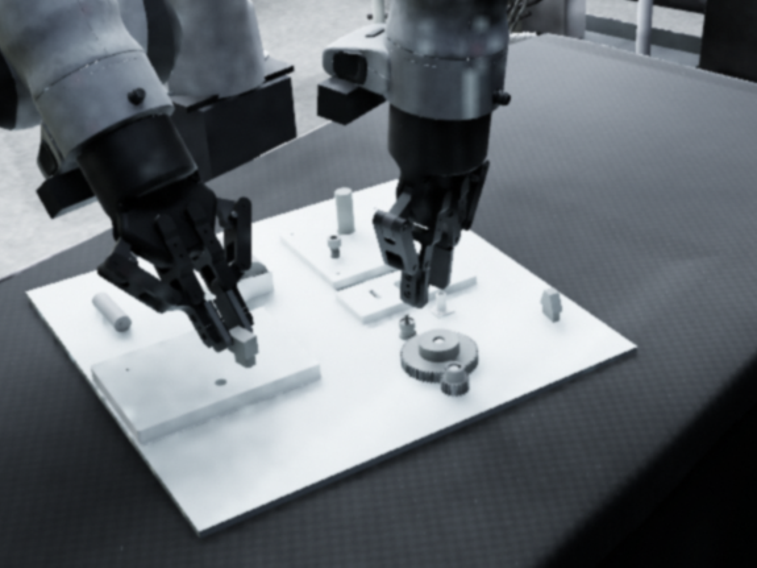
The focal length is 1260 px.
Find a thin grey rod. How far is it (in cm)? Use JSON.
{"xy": [109, 312], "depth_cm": 106.2}
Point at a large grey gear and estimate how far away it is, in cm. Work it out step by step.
Pixel: (420, 353)
Endpoints: (401, 366), (476, 344)
Span in pixels = sqrt((476 - 401)^2 + (366 - 344)^2) = 78 px
Real span ≈ 6.4 cm
Distance = focal length * real span / span in pixels = 1260 * 6.4 / 78 = 103.4 cm
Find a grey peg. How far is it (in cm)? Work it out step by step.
Pixel: (342, 222)
Endpoints: (343, 188), (346, 234)
Span in pixels = sqrt((346 - 343)^2 + (234 - 188)^2) = 46 px
Real span ≈ 4.4 cm
Distance = focal length * real span / span in pixels = 1260 * 4.4 / 46 = 120.5 cm
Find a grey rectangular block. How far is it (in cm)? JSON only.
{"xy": [249, 345], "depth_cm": 92.7}
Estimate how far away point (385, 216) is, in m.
0.909
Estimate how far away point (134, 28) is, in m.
1.007
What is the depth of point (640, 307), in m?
1.094
